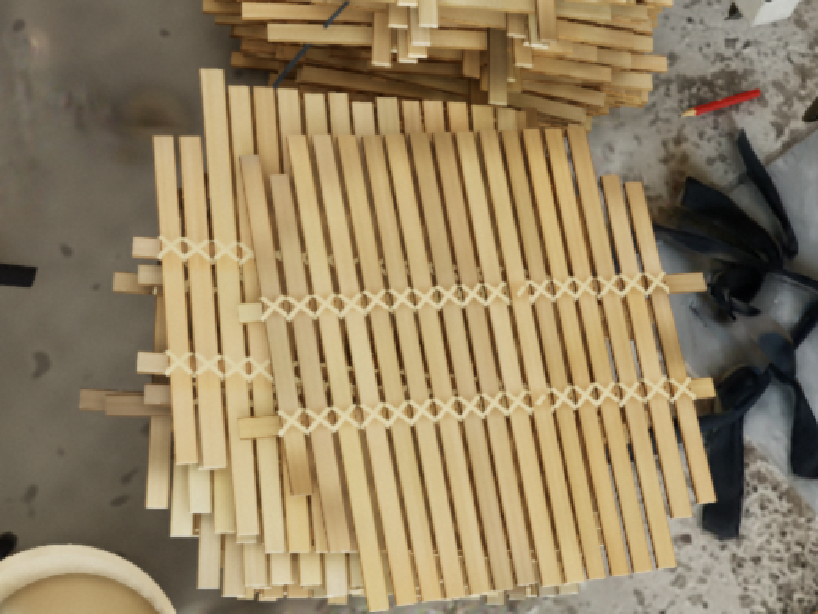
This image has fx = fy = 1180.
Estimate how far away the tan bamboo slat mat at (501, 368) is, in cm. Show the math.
True span ≈ 28.3 cm
Opposite edges: (273, 375), (684, 363)
Apparent span = √((684 - 273)² + (375 - 363)²) = 411 px
Distance = focal length × true span / apparent span = 1180 × 28.3 / 411 = 81.3 cm
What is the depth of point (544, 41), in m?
0.812
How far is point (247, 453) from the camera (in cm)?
73.8
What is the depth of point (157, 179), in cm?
78.3
